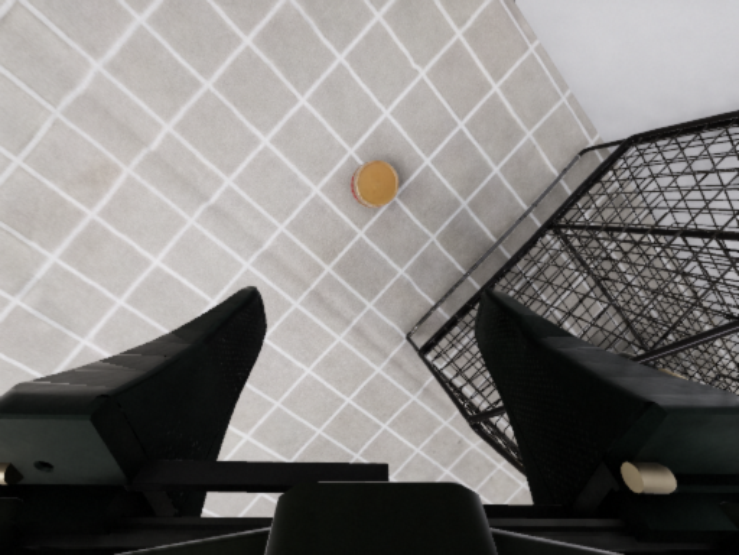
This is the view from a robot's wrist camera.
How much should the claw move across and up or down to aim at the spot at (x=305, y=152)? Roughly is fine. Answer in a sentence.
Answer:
You'd go 0.05m left and 0.04m up.
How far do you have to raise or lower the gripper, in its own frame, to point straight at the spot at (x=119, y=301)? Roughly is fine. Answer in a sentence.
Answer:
Move the gripper 0.05m down.
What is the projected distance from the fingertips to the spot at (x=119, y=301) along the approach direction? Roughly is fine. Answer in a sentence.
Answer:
That'd be 0.08m.
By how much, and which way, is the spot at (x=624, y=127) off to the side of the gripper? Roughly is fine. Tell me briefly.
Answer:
Probably 0.21m right.
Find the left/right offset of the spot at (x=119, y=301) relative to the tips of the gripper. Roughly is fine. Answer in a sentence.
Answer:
I'd say 0.18m left.
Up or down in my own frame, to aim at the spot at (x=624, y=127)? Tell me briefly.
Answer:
Up, in the image.
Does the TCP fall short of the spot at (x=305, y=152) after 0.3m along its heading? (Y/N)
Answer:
N
